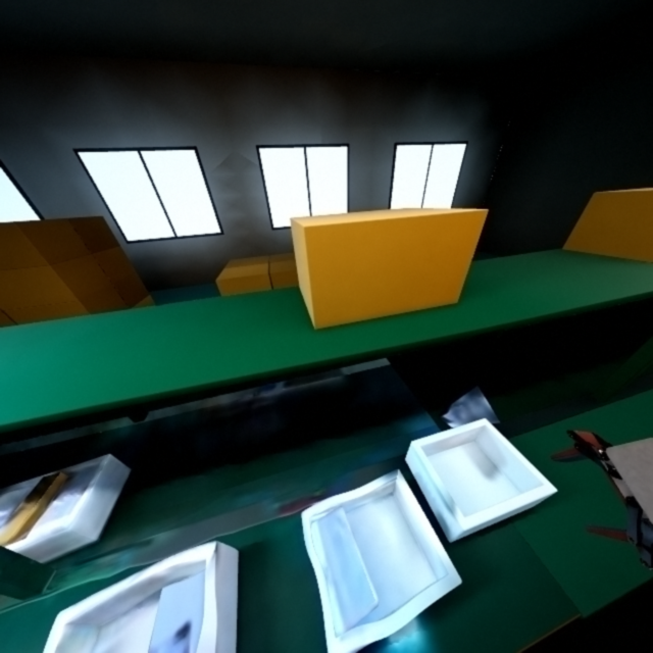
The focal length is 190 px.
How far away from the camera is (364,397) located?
0.832m

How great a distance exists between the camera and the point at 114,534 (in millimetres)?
521

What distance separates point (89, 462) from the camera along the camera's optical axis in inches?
22.59

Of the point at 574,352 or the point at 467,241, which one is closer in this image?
the point at 467,241

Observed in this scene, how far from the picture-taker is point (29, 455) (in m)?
0.710

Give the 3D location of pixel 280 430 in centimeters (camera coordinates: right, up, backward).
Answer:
(-17.6, -39.2, -73.4)

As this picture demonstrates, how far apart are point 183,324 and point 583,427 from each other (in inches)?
52.85

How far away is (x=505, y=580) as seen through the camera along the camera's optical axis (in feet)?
1.385

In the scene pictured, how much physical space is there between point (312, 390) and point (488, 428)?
626 millimetres

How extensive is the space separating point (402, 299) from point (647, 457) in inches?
14.98

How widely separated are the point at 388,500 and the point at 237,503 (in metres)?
0.429

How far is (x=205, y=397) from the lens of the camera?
88.2 centimetres

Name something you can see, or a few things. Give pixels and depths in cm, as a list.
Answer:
- green upright post (32, 580): 43.1 cm
- empty white box (458, 460): 60.0 cm
- pale blue packet (174, 597): 36.5 cm

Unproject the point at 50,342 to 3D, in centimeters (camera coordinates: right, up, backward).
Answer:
(-69.9, -4.0, -49.0)

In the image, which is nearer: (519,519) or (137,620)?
(137,620)

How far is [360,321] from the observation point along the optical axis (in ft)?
1.586

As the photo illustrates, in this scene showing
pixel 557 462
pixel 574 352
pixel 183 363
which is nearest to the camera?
pixel 183 363

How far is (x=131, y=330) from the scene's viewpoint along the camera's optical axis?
51.8cm
